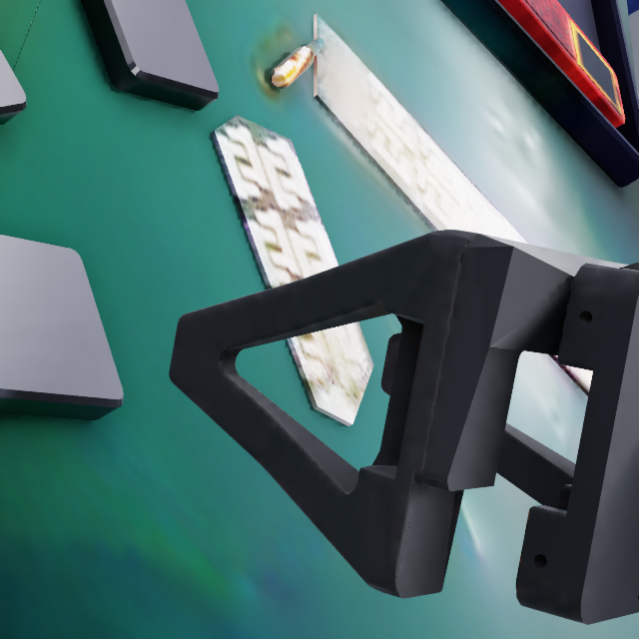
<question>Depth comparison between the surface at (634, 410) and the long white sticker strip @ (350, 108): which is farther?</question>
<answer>The long white sticker strip @ (350, 108).</answer>
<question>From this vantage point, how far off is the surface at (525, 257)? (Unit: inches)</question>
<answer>12.0 in.</answer>
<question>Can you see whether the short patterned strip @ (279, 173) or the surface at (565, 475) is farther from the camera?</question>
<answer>The short patterned strip @ (279, 173).</answer>
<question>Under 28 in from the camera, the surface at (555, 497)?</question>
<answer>Yes.</answer>
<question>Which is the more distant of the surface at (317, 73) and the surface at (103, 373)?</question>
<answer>The surface at (317, 73).</answer>
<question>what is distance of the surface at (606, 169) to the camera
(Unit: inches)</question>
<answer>39.0 in.</answer>
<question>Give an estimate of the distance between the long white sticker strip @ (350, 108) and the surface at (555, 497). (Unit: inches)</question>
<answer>14.1 in.</answer>
